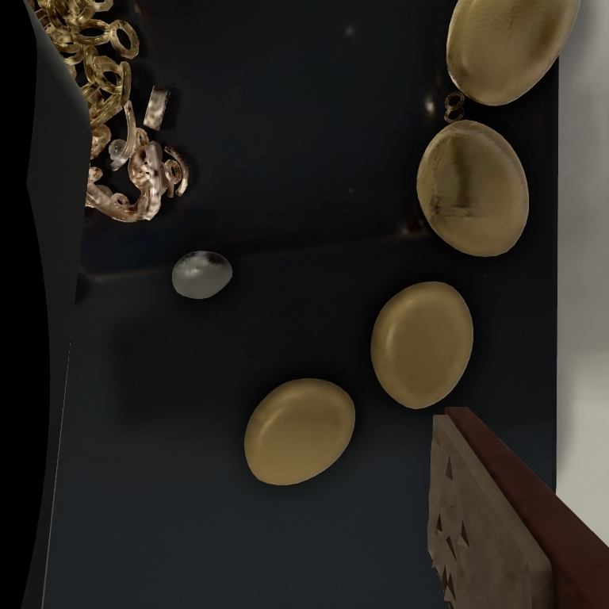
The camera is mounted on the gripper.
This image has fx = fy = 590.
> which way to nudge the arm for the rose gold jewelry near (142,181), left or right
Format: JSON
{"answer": "left"}
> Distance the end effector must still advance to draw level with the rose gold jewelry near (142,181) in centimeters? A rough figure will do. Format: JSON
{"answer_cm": 3}
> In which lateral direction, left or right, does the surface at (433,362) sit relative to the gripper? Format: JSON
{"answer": "right"}
